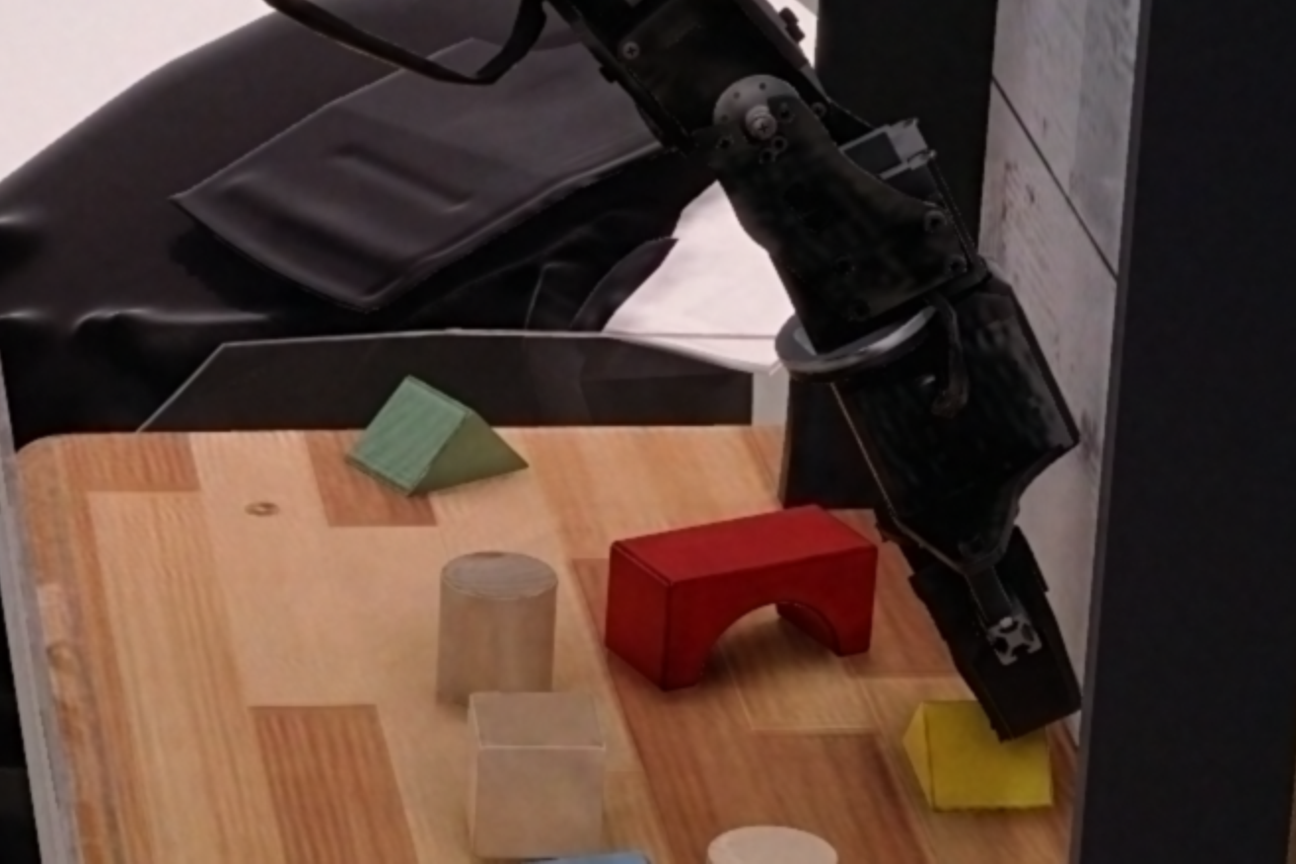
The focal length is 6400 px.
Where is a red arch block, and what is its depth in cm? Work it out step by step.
Position in the image: (661, 596)
Opposite edges: (605, 622), (875, 572)
Size in pixels = √((875 − 605)² + (622 − 572)²) = 275 px
True size ≈ 6.8 cm
Distance = focal length × true size ÷ size in pixels = 6400 × 6.8 ÷ 275 = 158.3 cm
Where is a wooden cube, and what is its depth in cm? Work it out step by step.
Position in the image: (543, 799)
Opposite edges: (534, 692), (534, 858)
Size in pixels = 858 − 692 = 166 px
True size ≈ 4.0 cm
Distance = focal length × true size ÷ size in pixels = 6400 × 4.0 ÷ 166 = 154.2 cm
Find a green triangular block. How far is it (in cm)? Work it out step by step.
Position in the image: (462, 448)
Opposite edges: (417, 494), (467, 408)
Size in pixels = √((467 − 417)² + (494 − 408)²) = 99 px
True size ≈ 2.6 cm
Distance = focal length × true size ÷ size in pixels = 6400 × 2.6 ÷ 99 = 168.1 cm
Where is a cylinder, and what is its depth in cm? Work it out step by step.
Position in the image: (482, 612)
Opposite edges: (438, 626), (554, 631)
Size in pixels = √((554 − 438)² + (631 − 626)²) = 116 px
True size ≈ 2.8 cm
Distance = focal length × true size ÷ size in pixels = 6400 × 2.8 ÷ 116 = 154.5 cm
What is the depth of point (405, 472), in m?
1.677
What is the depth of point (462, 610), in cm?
154.6
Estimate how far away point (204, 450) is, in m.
1.698
